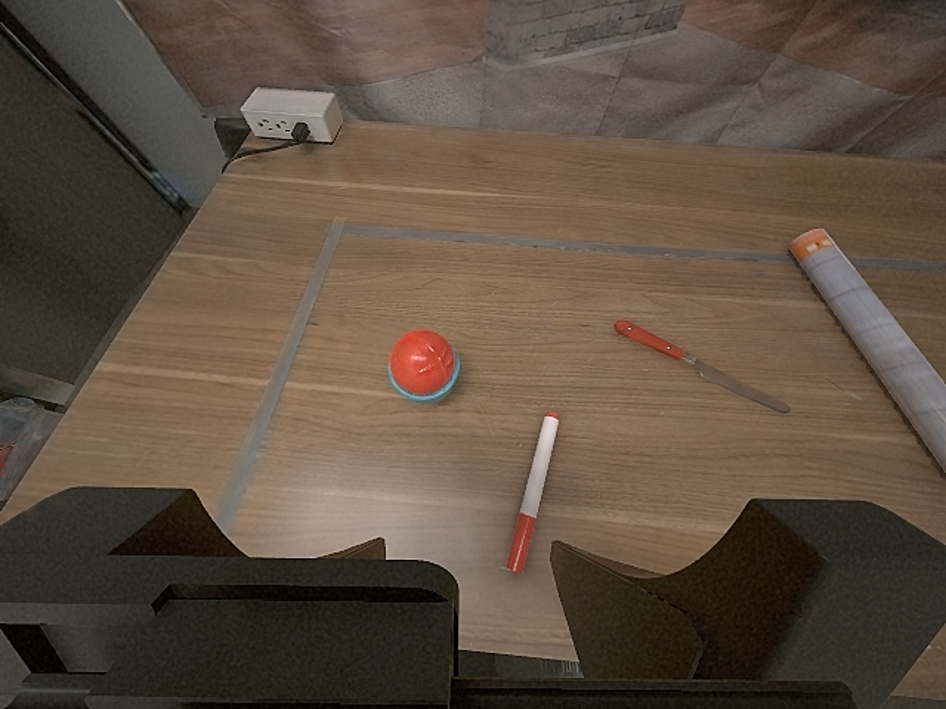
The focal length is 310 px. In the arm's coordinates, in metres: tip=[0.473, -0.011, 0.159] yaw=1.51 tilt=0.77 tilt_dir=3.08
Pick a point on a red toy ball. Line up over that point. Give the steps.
Red toy ball: at (432, 368)
Where the gripper would land: (467, 522)
Gap right in the image ≈ -0.036 m
Gap up in the image ≈ 0.130 m
Image right, in the arm's axes = (cos(yaw), sin(yaw)) = (cos(1.51), sin(1.51)) = (0.061, 0.998)
Image up, in the arm's axes = (-sin(yaw), cos(yaw)) = (-0.998, 0.061)
Move = gap right × image right + gap up × image up = -0.036 × (0.061, 0.998) + 0.130 × (-0.998, 0.061) = (-0.132, -0.028) m
Target = tip + move = (0.473, -0.011) + (-0.132, -0.028) = (0.341, -0.039) m
Length of the move = √((-0.132)² + (-0.028)²) = 0.135 m
Already lined up (within 0.02 m)? 0.135 ≥ 0.02, so no
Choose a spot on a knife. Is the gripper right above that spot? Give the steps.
Knife: at (735, 387)
Where the gripper would land: (467, 522)
Gap right in the image ≈ 0.311 m
Gap up in the image ≈ 0.145 m
Image right, in the arm's axes = (cos(yaw), sin(yaw)) = (cos(1.51), sin(1.51)) = (0.061, 0.998)
Image up, in the arm's axes = (-sin(yaw), cos(yaw)) = (-0.998, 0.061)
Move = gap right × image right + gap up × image up = 0.311 × (0.061, 0.998) + 0.145 × (-0.998, 0.061) = (-0.126, 0.319) m
Target = tip + move = (0.473, -0.011) + (-0.126, 0.319) = (0.347, 0.308) m
Length of the move = √((-0.126)² + 0.319²) = 0.343 m
Lined up (within 0.02 m)? 0.343 ≥ 0.02, so no
